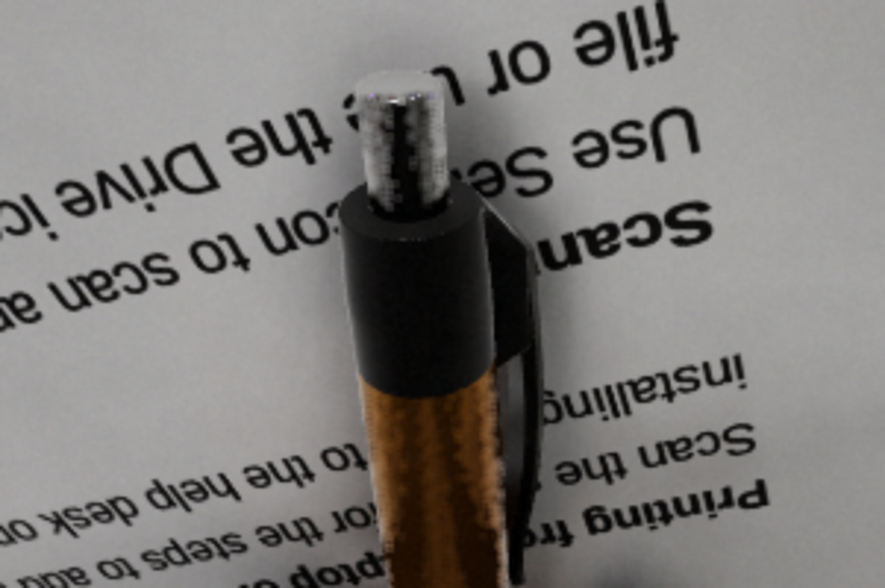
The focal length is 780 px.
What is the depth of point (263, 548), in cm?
9.1
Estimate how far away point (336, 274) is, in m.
0.071
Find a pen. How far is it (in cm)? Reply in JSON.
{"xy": [433, 327], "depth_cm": 5.8}
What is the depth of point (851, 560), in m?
0.092
